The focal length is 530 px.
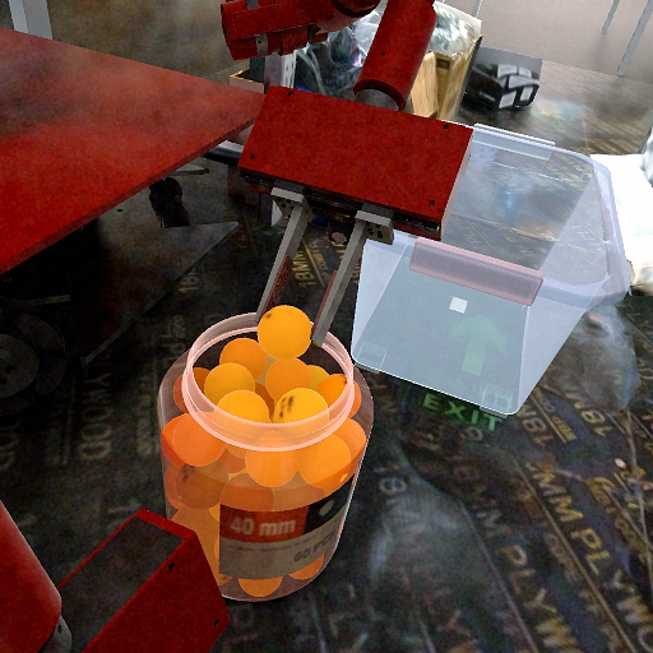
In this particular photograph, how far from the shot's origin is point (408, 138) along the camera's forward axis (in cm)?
38.6

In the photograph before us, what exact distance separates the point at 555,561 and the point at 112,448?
47.3 cm

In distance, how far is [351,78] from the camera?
92.3 centimetres

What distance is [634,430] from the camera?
2.287ft

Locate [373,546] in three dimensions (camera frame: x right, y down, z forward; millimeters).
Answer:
(46, 216, 522)

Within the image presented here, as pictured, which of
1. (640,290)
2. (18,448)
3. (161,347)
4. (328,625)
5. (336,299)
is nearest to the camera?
(336,299)

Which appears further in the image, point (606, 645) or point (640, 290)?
point (640, 290)

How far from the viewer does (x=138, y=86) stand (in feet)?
2.292

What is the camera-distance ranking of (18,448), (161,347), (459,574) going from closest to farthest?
1. (459,574)
2. (18,448)
3. (161,347)

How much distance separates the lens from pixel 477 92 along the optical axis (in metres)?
1.842

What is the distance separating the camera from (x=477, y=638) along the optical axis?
46.9 cm

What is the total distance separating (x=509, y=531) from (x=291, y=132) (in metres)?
0.450

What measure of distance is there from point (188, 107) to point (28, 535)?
50.4 cm

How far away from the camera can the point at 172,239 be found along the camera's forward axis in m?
0.673

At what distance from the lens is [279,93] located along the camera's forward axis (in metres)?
0.416

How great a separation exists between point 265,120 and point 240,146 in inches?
22.34

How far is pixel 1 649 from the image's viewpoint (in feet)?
0.633

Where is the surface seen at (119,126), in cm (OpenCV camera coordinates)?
(-22.7, -21.9, 58.3)

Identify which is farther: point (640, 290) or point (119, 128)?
point (640, 290)

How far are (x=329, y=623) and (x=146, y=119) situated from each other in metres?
0.559

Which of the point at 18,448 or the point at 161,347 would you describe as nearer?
the point at 18,448

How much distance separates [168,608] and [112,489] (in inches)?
11.96

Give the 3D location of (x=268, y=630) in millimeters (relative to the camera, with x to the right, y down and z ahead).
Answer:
(-49, 258, 451)
